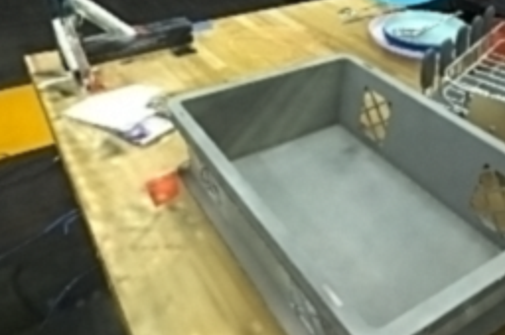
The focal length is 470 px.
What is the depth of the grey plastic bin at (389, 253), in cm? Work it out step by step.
Physical size ≈ 40.9 cm
Opposite edges: (299, 63), (487, 334)
Size in the image = √((487 − 299)² + (334 − 63)²) = 330 px
Depth = focal length × physical size / size in the image = 470 × 40.9 / 330 = 58.3 cm
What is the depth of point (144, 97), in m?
0.793
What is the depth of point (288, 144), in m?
0.710
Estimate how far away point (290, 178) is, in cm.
64.5
